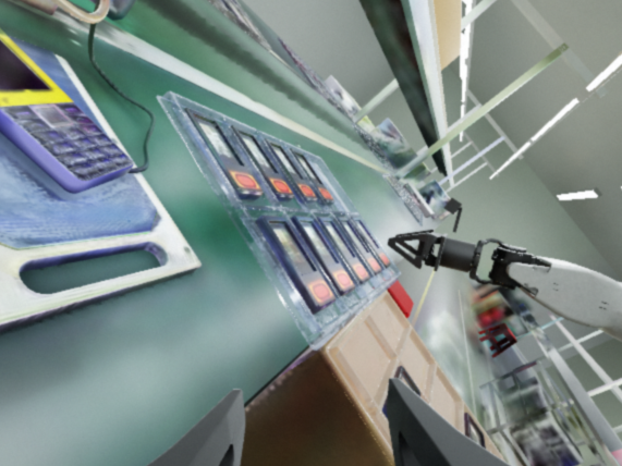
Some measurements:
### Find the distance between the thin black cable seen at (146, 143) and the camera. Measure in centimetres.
31.7 cm

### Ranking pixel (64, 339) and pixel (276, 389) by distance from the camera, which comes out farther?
Pixel (276, 389)

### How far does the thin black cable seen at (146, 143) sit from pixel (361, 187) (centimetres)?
82.4 cm

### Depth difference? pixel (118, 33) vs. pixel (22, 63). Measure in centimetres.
20.5 cm

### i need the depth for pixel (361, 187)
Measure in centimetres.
108.0 cm

